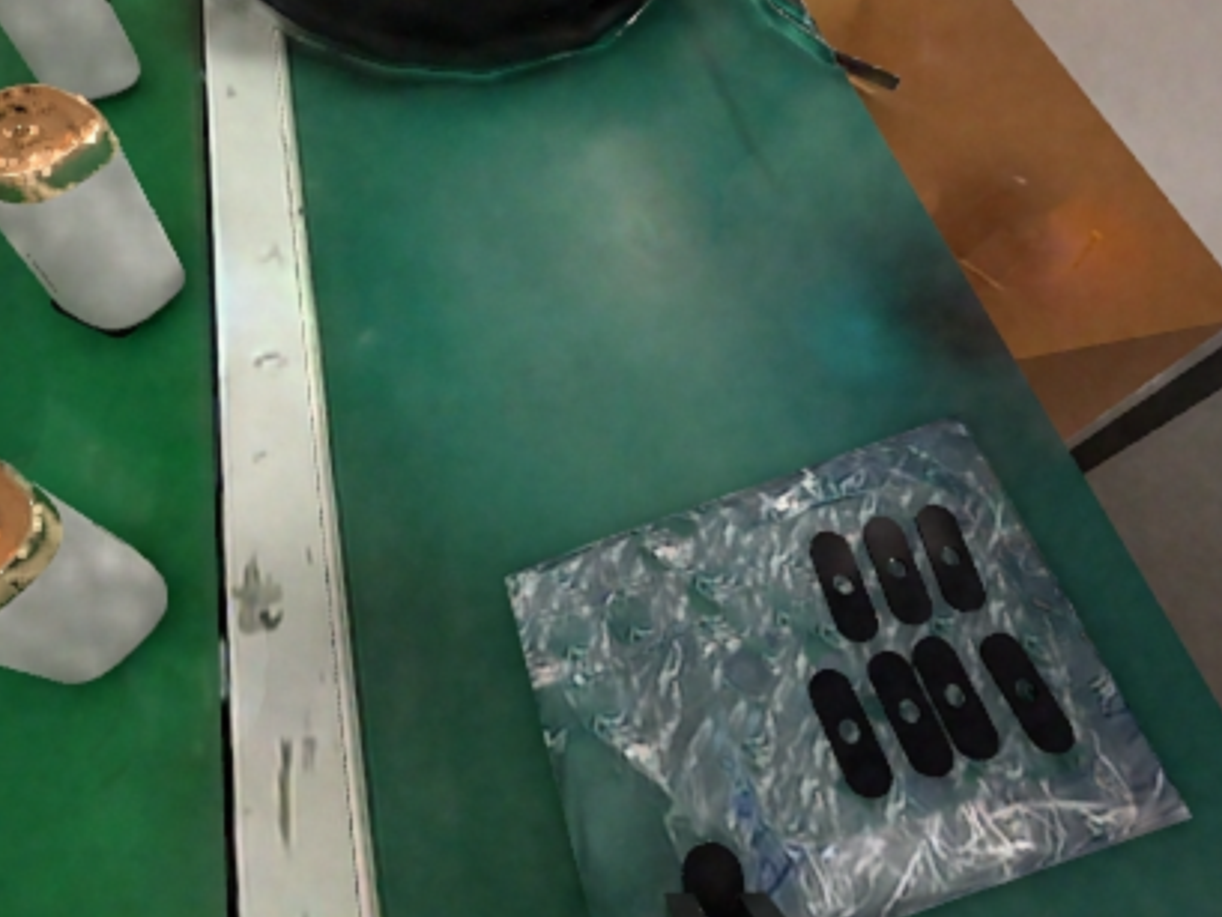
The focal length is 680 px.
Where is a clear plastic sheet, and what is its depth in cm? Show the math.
Position in the image: (697, 658)
Edges: (559, 793), (1076, 615)
Apparent size = sqrt((1076 - 559)^2 + (793 - 615)^2) = 547 px
Physical size ≈ 19.7 cm
Distance = focal length * physical size / apparent size = 680 * 19.7 / 547 = 24.5 cm
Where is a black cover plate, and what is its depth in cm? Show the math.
Position in the image: (835, 563)
Edges: (821, 531), (864, 641)
Apparent size = sqrt((864 - 821)^2 + (641 - 531)^2) = 118 px
Physical size ≈ 4.2 cm
Distance = focal length * physical size / apparent size = 680 * 4.2 / 118 = 24.2 cm
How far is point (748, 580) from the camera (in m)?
0.25
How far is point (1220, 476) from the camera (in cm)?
30.4
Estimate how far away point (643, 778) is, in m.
0.22
